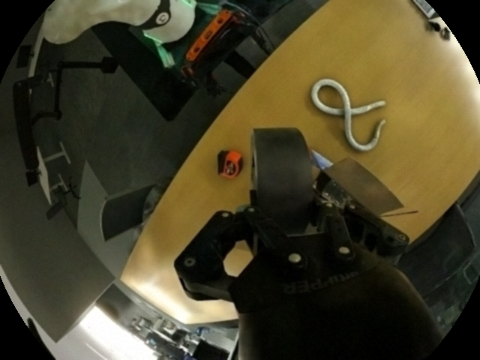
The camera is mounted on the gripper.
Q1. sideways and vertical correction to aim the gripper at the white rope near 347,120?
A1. 25.2 cm to the right / 8.8 cm up.

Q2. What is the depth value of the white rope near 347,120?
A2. 40.7 cm.

